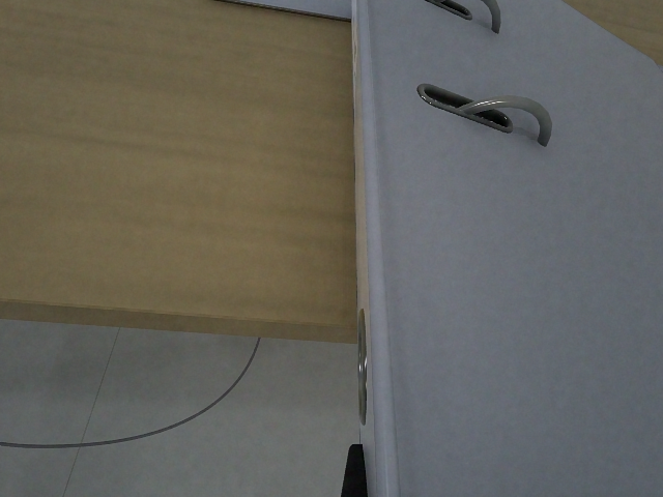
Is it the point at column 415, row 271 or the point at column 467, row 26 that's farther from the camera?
The point at column 467, row 26 is the more distant one.
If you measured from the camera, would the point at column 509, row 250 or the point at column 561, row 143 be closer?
The point at column 509, row 250.
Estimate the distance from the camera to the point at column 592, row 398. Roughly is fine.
Maybe 8 cm.
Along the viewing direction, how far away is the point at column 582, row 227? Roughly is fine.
The point at column 582, row 227 sits about 12 cm away.
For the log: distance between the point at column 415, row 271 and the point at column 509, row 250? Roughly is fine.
Approximately 3 cm.
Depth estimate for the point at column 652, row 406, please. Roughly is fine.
Estimated at 9 cm.
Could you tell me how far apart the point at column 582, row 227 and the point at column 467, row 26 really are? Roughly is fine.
That's roughly 11 cm.
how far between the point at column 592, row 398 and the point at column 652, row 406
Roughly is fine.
2 cm
